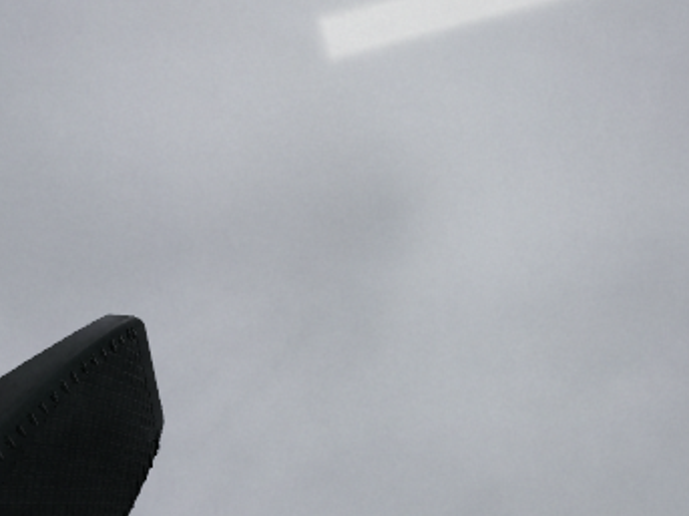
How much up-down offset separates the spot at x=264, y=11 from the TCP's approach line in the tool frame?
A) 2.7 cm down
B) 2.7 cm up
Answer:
B
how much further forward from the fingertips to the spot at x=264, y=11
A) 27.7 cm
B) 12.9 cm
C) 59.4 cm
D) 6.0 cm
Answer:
B
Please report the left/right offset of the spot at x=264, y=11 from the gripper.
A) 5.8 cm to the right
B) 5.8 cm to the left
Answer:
B
